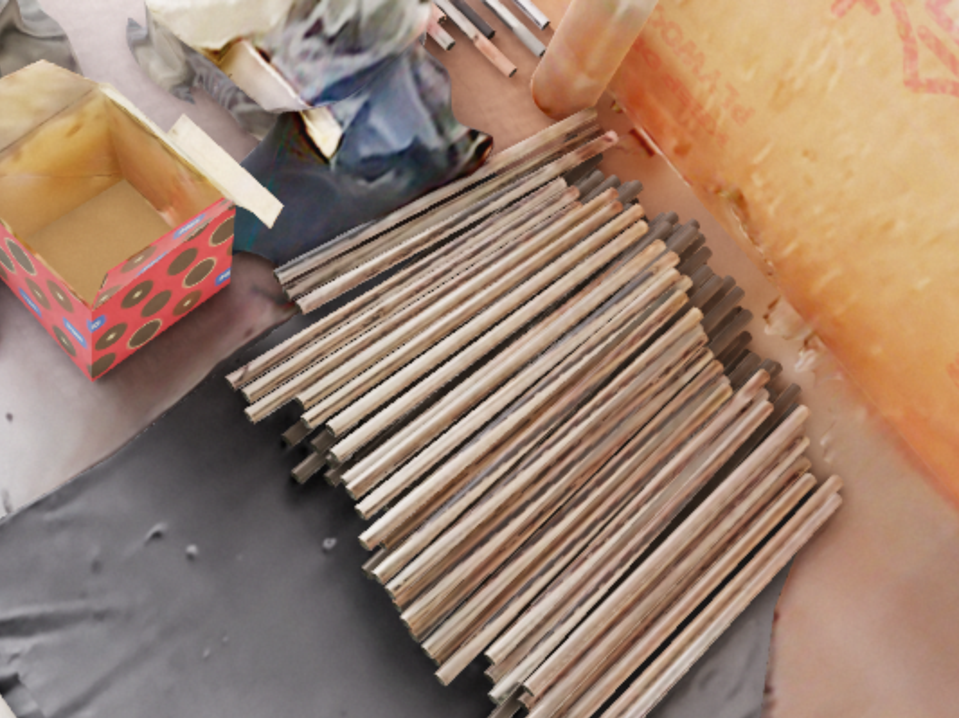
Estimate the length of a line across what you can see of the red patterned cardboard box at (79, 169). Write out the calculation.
Real size ≈ 21.6 cm
Edge pixels: (1, 79), (197, 305)
Size in pixels = √((197 − 1)² + (305 − 79)²) = 299 px
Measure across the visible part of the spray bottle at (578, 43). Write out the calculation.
Real size ≈ 6.4 cm
Edge pixels: (555, 30), (616, 67)
Size in pixels = √((616 − 555)² + (67 − 30)²) = 71 px
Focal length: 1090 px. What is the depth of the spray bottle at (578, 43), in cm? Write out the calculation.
Depth = focal length × real size / size in pixels = 1090 × 6.4 / 71 = 98.3 cm
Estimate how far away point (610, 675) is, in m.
0.84
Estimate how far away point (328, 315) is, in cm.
88.0
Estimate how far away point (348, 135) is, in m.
0.93
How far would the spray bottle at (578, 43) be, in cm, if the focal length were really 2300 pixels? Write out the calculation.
Depth = focal length × real size / size in pixels = 2300 × 6.4 / 71 = 207.3 cm
